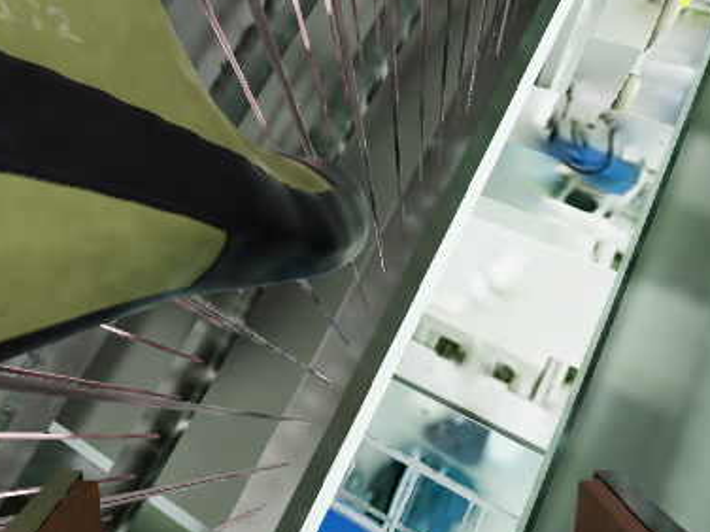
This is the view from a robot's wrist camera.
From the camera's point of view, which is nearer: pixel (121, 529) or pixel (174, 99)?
pixel (174, 99)
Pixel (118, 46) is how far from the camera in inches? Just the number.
4.6
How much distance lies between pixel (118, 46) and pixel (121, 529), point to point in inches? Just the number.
32.8
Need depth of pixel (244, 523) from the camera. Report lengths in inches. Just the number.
28.9
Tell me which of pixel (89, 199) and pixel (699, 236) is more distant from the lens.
pixel (699, 236)
